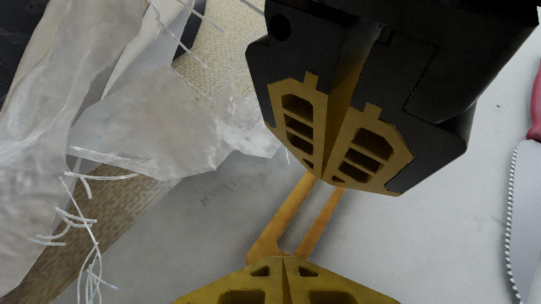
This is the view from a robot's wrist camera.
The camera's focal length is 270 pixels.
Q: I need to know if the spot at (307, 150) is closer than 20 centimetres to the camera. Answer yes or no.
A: Yes.
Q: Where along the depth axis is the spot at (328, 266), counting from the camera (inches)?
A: 5.3 inches.
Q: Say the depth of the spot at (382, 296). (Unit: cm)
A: 6.6 centimetres.
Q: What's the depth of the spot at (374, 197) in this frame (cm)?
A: 15.4 centimetres.
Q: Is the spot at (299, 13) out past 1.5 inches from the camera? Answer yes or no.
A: Yes.
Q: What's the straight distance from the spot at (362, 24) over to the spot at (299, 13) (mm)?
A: 15 millimetres.
